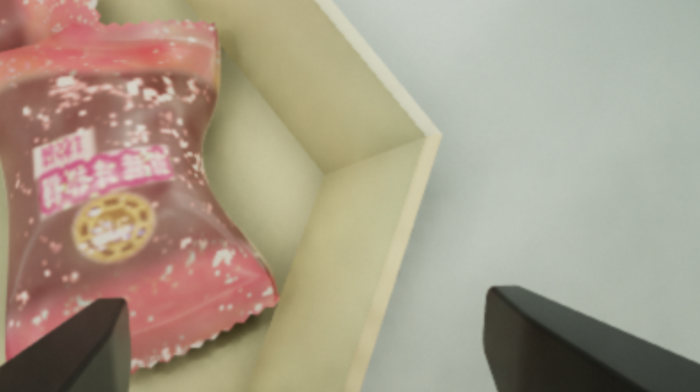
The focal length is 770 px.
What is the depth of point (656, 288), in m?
0.183
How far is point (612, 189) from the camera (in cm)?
18.7
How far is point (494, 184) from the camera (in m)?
0.184
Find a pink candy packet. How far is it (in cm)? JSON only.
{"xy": [106, 191], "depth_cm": 13.5}
